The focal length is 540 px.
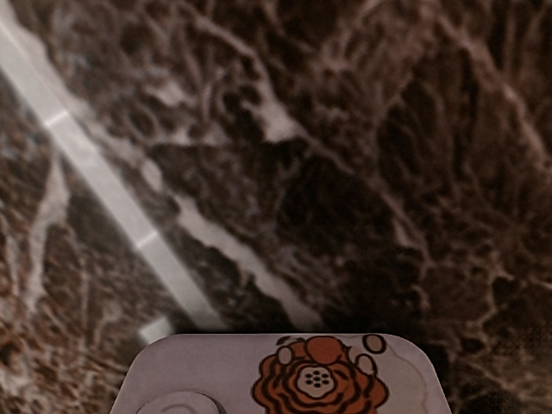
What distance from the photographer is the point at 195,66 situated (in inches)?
3.76

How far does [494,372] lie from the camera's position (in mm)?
113

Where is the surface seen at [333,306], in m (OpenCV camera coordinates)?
(0.012, 0.020, 0.110)

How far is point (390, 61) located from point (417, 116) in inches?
0.43

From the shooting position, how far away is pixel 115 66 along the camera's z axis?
9.6cm

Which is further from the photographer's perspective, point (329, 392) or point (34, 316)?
point (34, 316)

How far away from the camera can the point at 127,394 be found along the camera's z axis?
0.09m

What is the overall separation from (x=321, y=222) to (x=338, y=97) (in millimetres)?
24

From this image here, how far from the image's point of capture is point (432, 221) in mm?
103

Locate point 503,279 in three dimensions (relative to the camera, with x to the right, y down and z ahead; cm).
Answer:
(4.4, 1.4, 10.6)

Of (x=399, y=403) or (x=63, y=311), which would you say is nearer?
(x=399, y=403)

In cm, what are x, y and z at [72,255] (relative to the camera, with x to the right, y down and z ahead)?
(-4.1, 1.0, 10.9)

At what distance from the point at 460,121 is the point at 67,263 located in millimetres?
80

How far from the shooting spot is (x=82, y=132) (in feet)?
0.33

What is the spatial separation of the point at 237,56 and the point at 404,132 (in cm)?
3.3

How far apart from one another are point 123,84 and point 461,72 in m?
0.06

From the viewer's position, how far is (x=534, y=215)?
101 millimetres

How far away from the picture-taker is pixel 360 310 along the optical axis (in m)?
0.11

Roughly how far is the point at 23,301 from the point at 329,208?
6.6 centimetres

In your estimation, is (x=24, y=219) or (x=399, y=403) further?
(x=24, y=219)

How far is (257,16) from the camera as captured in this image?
9.2 centimetres
